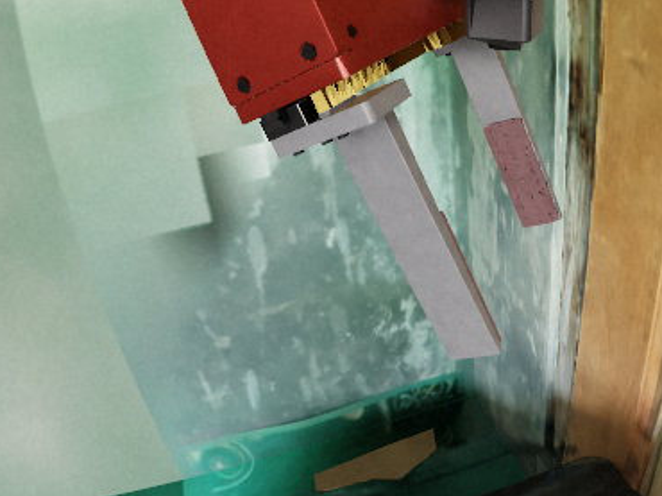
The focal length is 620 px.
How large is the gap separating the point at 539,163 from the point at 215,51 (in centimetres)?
16.8

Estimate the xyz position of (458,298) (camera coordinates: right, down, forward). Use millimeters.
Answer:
(43, 17, 204)

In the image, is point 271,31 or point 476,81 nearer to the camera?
point 271,31

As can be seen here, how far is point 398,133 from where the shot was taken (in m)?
0.186

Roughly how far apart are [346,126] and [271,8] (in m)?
0.038

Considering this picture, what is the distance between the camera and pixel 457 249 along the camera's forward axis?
200mm

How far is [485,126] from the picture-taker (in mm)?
280

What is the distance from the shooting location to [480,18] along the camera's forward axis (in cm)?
19.7

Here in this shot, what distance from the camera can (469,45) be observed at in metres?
0.265

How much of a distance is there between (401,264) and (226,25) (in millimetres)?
96

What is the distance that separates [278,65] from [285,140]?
0.083 feet

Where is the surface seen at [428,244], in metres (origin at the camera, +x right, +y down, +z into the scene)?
(0.031, -0.001, 0.199)

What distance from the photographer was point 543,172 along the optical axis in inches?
10.89

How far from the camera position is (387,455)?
3.230ft

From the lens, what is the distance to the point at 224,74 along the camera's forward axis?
17.4 centimetres
